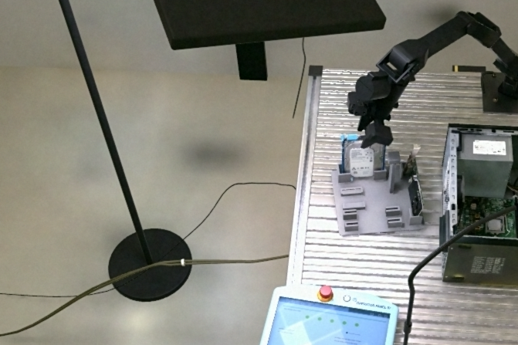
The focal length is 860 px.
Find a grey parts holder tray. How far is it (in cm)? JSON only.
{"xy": [384, 199], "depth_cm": 223.1}
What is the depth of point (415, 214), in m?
2.149
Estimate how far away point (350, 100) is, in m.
2.056
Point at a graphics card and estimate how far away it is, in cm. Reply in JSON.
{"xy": [410, 166], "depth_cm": 222.5}
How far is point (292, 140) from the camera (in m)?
3.414
